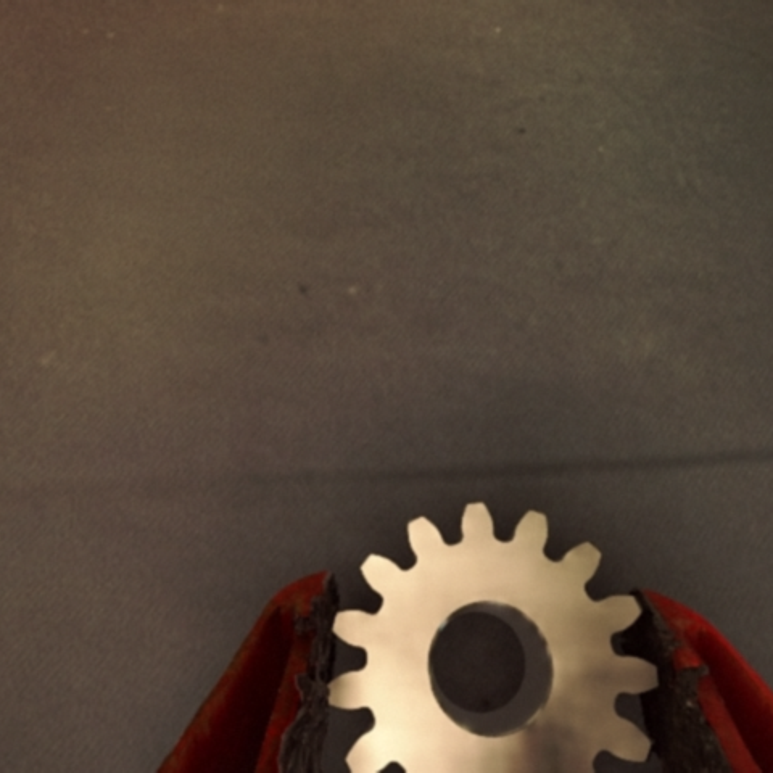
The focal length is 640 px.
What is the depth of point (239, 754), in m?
0.072
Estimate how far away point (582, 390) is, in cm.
14.0
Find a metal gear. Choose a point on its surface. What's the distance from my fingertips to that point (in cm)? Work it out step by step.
Where the fingertips would meet: at (481, 619), depth ≈ 10.0 cm
Metal gear: at (419, 599), depth ≈ 8.4 cm
Forward = object depth - fingertip depth = 8.4 - 10.0 = -1.6 cm
Right of the fingertips ≈ -1.0 cm
Down from the fingertips ≈ -0.8 cm
Total distance = √(forward² + right² + down²) = √((-1.6)² + (-1.0)² + (-0.8)²) = 2.0 cm
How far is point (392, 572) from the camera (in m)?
0.086
